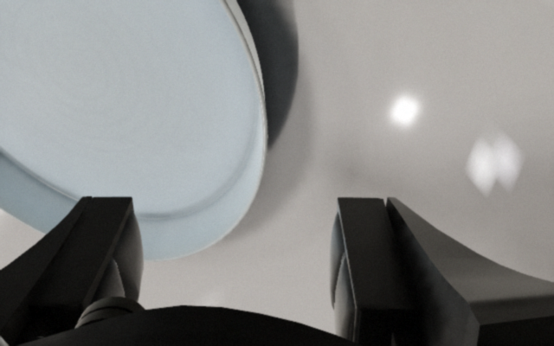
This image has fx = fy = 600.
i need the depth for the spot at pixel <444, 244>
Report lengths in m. 0.11 metres
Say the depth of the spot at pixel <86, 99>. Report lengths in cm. 25 centimetres
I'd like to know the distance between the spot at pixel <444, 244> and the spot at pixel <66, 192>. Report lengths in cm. 23 centimetres
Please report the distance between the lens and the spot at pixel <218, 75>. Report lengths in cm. 22 centimetres
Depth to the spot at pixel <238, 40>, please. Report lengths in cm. 21 centimetres
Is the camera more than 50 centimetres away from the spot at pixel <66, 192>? No
